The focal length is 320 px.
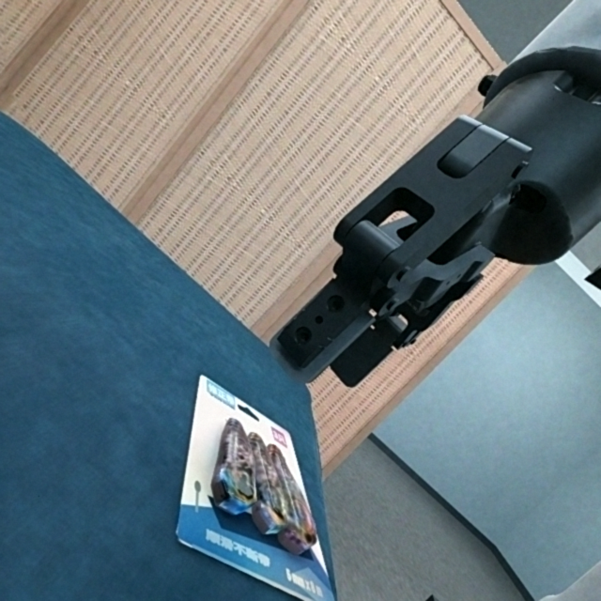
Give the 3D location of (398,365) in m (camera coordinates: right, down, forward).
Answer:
(0.323, 0.215, 1.039)

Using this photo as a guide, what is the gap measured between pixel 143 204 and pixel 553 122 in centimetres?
99.1

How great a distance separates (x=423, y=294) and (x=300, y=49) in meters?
1.03

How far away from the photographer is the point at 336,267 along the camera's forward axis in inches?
4.56

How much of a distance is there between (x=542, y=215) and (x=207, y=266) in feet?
3.02

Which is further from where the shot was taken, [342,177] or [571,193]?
[342,177]

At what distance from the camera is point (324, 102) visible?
2.977ft

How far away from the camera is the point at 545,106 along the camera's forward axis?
122mm

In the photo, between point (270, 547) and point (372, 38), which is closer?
point (270, 547)

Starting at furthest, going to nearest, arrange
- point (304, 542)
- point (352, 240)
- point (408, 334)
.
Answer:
point (304, 542), point (408, 334), point (352, 240)

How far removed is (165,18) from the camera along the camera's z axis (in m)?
0.88

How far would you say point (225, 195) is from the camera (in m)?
0.93

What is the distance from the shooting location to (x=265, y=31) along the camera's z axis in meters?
0.87

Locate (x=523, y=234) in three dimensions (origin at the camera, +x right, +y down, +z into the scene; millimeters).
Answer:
(100, -30, 142)

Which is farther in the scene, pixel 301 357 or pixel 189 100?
pixel 189 100

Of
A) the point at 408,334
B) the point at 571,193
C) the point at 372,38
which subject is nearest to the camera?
the point at 571,193

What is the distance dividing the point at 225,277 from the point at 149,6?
77.7 centimetres

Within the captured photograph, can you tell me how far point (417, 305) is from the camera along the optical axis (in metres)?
0.16

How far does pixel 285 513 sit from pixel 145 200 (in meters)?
0.93

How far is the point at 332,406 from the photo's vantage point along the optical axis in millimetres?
1045

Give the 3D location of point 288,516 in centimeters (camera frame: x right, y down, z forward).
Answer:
(-0.8, 15.0, 22.0)

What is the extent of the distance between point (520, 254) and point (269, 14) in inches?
41.63

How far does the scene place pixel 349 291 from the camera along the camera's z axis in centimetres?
10.9
